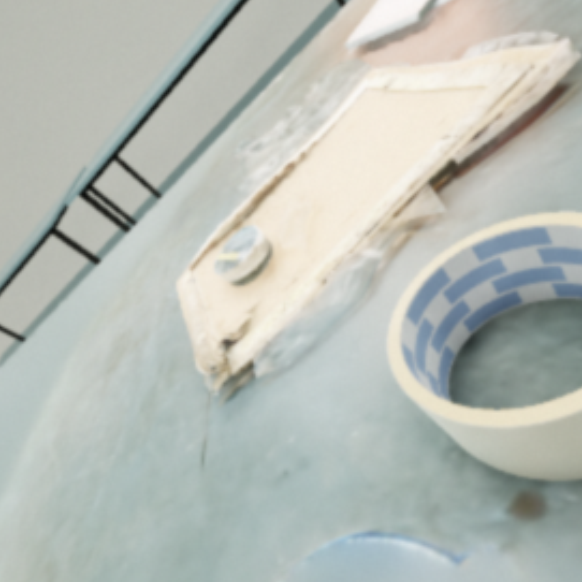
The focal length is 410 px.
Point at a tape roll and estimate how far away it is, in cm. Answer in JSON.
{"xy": [525, 252], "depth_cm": 16.4}
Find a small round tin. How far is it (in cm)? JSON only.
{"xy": [241, 237], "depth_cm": 38.6}
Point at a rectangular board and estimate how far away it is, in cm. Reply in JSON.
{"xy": [338, 237], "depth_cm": 30.4}
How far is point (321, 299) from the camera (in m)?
0.276
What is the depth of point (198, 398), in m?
0.338
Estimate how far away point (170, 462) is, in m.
0.316
